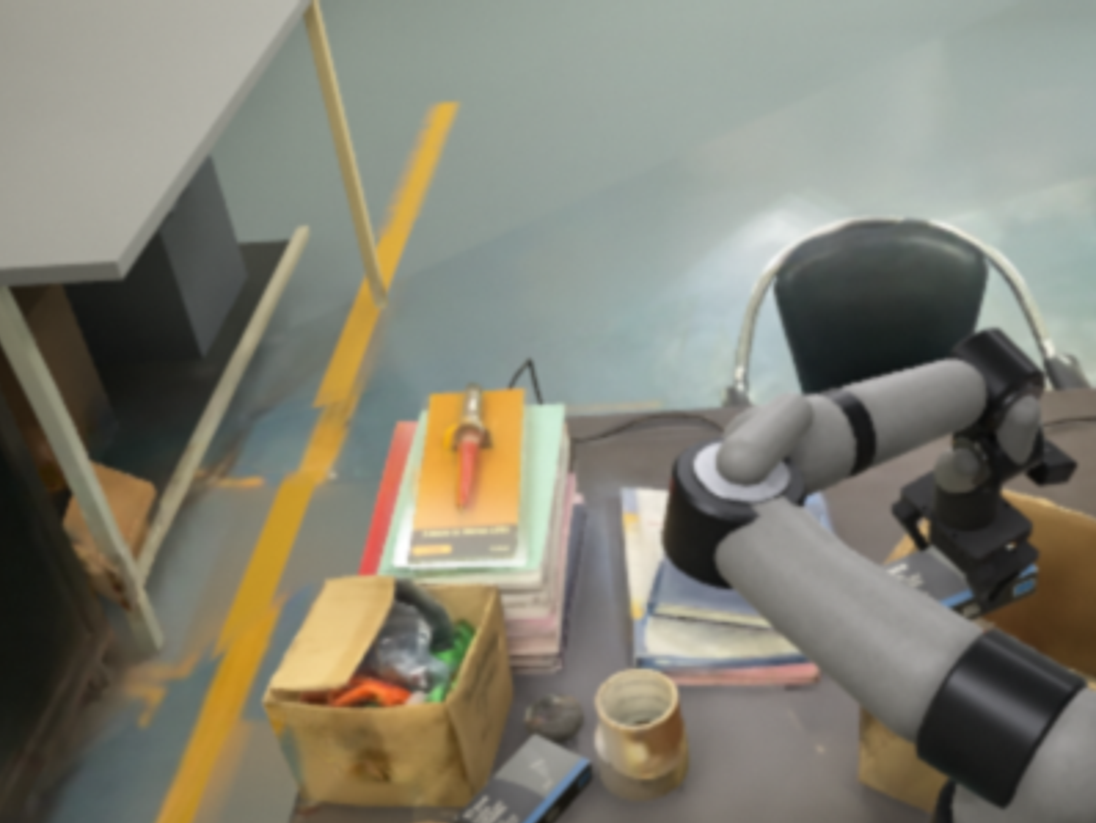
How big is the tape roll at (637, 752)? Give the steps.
Actual span ≈ 11.6 cm
Edge pixels: (630, 669), (652, 778)
Span in pixels = sqrt((652 - 630)^2 + (778 - 669)^2) = 111 px
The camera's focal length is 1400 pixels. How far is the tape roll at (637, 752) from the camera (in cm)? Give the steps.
Depth = focal length * actual span / span in pixels = 1400 * 11.6 / 111 = 146.3 cm
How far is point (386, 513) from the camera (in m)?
1.67
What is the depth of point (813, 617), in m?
0.82
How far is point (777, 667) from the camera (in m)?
1.61
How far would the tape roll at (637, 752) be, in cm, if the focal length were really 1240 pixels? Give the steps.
Depth = focal length * actual span / span in pixels = 1240 * 11.6 / 111 = 129.6 cm
